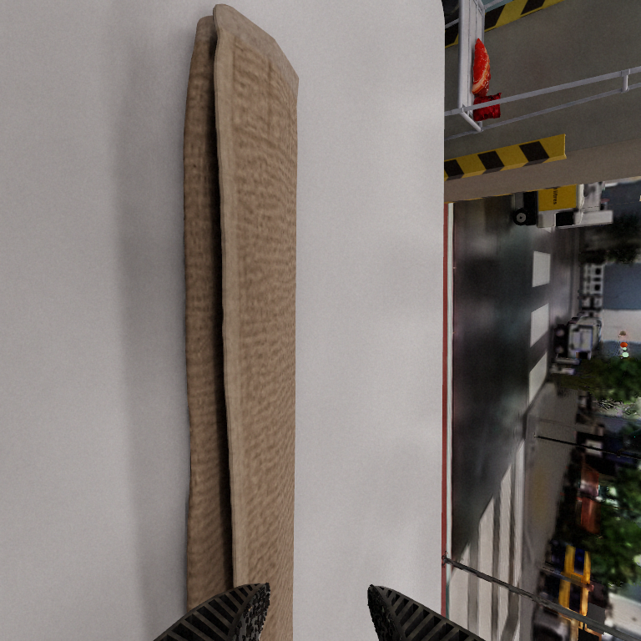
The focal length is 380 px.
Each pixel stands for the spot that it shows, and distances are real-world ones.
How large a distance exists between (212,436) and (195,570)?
0.078 metres

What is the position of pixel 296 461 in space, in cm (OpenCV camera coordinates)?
(-2.0, 11.9, 32.2)

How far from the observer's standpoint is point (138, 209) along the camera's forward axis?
208mm

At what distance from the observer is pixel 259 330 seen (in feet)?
0.739

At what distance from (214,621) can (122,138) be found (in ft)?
0.700

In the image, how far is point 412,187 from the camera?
0.470 meters

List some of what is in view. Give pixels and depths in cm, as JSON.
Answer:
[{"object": "long brown towel", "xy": [257, 126], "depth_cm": 21.5}, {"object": "rack", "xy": [466, 59], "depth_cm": 160.5}]

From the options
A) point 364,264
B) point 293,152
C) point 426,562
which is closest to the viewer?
point 293,152

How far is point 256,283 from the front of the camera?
0.725ft

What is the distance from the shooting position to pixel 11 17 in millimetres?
162

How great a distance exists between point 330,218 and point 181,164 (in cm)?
14.7

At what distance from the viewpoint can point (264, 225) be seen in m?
0.225

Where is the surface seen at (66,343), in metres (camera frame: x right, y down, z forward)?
(-0.122, 0.011, 0.183)

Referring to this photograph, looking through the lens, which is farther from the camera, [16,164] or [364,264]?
[364,264]

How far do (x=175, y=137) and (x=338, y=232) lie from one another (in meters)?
0.167

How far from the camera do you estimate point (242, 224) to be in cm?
21.0

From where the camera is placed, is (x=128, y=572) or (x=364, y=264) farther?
(x=364, y=264)

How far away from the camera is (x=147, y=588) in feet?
0.728
